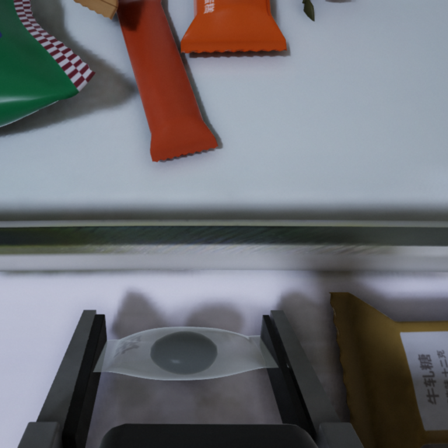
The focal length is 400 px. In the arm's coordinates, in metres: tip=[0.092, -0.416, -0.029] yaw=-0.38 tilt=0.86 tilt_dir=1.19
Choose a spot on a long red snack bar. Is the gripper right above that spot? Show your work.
Long red snack bar: at (153, 38)
Where the gripper would land: (182, 337)
Error right in the image ~ -0.013 m
Error up in the image ~ 0.142 m
Image right, in the arm's axes = (cos(yaw), sin(yaw)) = (cos(-0.38), sin(-0.38)) = (0.929, -0.371)
Image up, in the arm's axes = (-sin(yaw), cos(yaw)) = (0.371, 0.929)
Move = error right * image right + error up * image up = -0.013 * (0.929, -0.371) + 0.142 * (0.371, 0.929) = (0.041, 0.137) m
Target = tip + move = (0.092, -0.416) + (0.041, 0.137) = (0.133, -0.279) m
Length of the move = sqrt(0.041**2 + 0.137**2) = 0.143 m
Lined up (within 0.02 m)? 0.143 >= 0.02, so no
